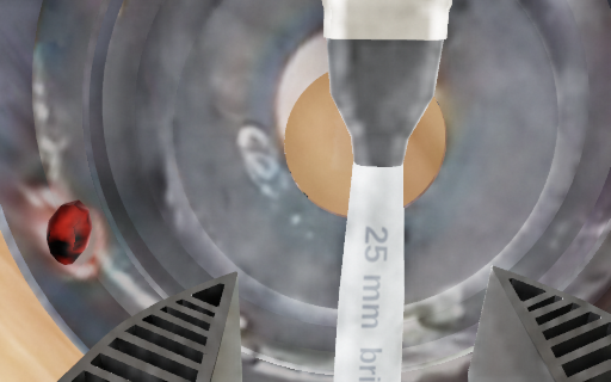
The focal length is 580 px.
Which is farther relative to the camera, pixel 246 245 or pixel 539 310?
pixel 246 245

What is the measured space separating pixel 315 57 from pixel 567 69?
0.178ft

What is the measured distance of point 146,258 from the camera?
5.48 inches

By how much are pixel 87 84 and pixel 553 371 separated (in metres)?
0.102

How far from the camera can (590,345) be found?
0.240 ft

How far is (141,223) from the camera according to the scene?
0.140 metres

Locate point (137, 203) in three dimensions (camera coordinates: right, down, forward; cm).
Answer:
(-4.0, 0.3, 13.9)

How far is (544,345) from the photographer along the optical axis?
0.073 m

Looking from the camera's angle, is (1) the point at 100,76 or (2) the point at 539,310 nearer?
(2) the point at 539,310

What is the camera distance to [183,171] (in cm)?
12.6

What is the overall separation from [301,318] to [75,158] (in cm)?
6.7

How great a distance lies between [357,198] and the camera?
0.360 feet

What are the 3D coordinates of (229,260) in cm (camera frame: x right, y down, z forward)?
(-1.8, 1.6, 13.4)

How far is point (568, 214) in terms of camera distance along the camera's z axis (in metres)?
0.140

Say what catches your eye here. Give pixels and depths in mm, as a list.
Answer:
- paintbrush (406,35): 99 mm

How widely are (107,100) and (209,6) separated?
3.3 cm

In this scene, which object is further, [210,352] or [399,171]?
[399,171]

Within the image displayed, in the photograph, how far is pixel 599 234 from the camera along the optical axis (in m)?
0.133
